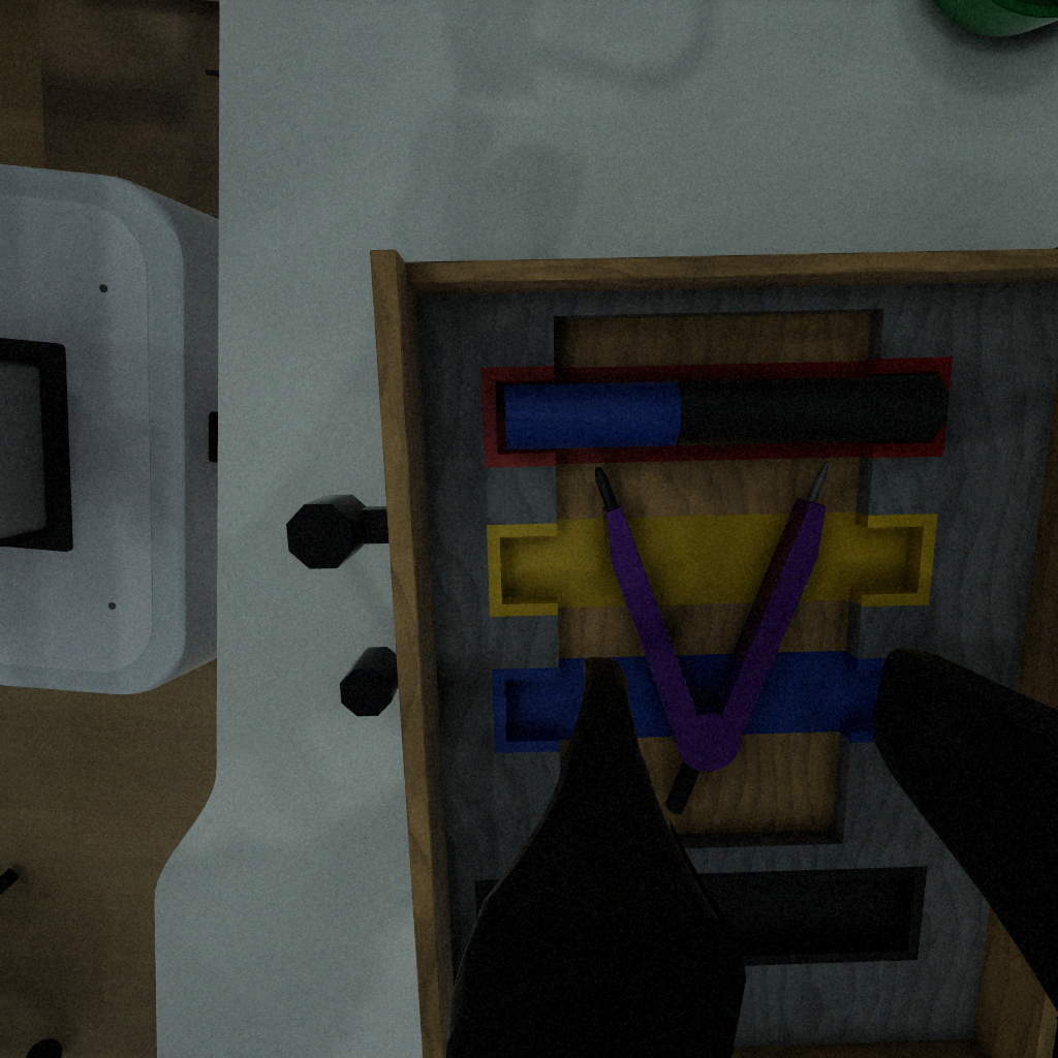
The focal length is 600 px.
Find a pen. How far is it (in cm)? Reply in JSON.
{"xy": [786, 409], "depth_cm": 13.0}
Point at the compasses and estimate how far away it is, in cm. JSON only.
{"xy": [715, 734], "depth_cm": 15.0}
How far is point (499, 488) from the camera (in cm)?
14.1
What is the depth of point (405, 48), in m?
0.20
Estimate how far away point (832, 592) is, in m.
0.15
